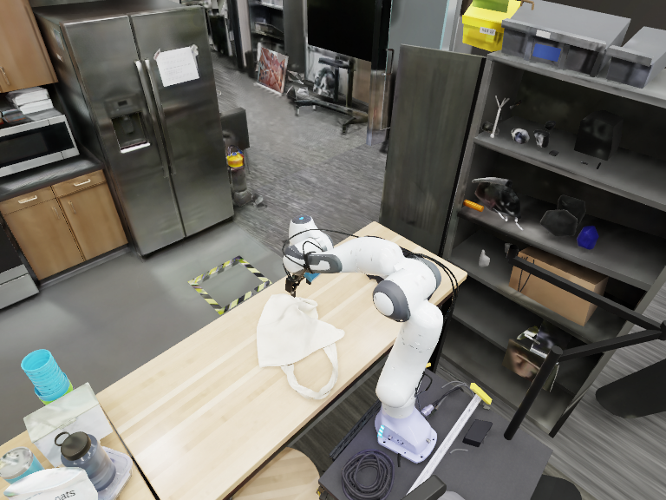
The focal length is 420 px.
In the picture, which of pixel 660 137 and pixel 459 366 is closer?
pixel 660 137

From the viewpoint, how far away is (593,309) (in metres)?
2.175

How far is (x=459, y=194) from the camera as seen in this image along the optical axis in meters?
2.245

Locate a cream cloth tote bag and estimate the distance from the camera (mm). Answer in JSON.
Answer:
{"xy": [284, 316], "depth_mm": 1728}

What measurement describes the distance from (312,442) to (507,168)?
6.333 feet

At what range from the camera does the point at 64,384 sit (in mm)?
1298

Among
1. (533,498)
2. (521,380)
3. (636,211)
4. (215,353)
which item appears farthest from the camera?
(521,380)

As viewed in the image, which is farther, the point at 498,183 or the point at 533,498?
the point at 498,183

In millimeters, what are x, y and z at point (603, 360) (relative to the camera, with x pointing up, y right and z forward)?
(-534, 1304, 2050)

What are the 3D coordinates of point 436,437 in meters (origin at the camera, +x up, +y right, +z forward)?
(-0.664, 0.368, 1.509)

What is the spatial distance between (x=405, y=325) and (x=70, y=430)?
1.023 metres

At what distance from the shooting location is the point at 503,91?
6.886 ft

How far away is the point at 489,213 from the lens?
2.280 meters

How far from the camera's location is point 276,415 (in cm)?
148.0

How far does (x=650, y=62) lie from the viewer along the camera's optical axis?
4.816 ft

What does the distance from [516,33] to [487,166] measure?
785mm

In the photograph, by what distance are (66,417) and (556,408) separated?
2595 mm

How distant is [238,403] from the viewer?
1.513 metres
